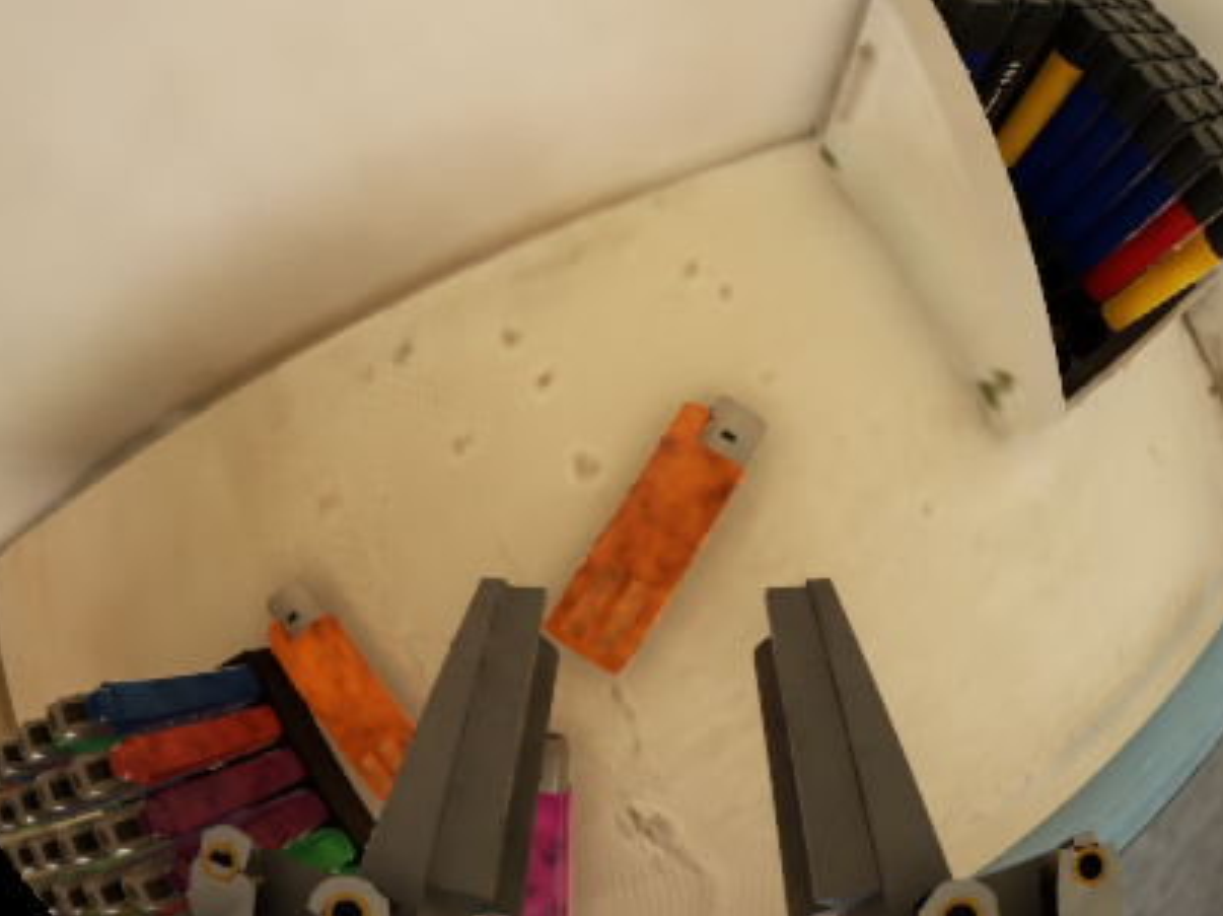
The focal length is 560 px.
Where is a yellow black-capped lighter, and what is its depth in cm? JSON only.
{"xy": [1191, 254], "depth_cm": 10.4}
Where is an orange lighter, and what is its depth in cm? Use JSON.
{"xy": [682, 470], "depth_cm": 13.9}
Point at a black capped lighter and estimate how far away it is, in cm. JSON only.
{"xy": [1148, 74], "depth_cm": 9.5}
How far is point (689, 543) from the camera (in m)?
0.133
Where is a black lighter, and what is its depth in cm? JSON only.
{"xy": [1026, 31], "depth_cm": 11.0}
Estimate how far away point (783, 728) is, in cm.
8.0
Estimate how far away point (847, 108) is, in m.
0.156
